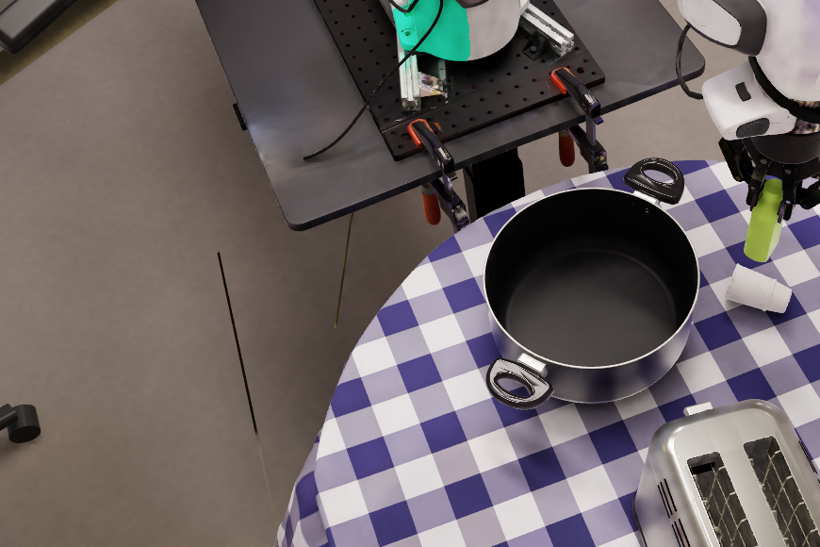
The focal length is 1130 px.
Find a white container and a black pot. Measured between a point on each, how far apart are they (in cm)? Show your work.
White container: at (762, 286), depth ≈ 132.3 cm
Black pot: at (605, 317), depth ≈ 135.1 cm
Offset across the image ≈ 18.5 cm
Depth offset = 135.1 - 132.3 = 2.8 cm
Total distance = √(offset across the image² + depth offset²) = √(18.5² + 2.8²) = 18.7 cm
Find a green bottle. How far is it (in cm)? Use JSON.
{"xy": [762, 227], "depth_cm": 120.9}
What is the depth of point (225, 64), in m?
1.58
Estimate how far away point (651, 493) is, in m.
1.09
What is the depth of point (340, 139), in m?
1.45
